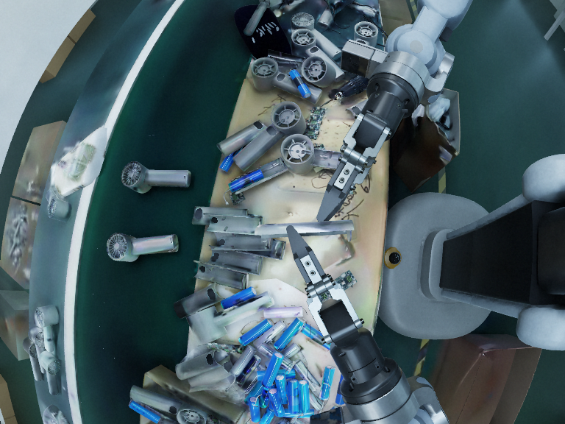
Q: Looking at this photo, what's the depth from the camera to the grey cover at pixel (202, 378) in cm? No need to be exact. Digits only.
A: 38
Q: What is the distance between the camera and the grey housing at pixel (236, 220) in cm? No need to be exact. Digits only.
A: 42
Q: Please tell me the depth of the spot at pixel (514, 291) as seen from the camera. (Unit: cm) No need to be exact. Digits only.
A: 27
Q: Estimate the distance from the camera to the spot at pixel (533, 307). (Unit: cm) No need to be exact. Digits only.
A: 22
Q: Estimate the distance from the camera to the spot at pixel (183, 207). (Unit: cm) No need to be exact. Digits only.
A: 48
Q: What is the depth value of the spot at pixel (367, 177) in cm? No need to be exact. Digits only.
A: 44
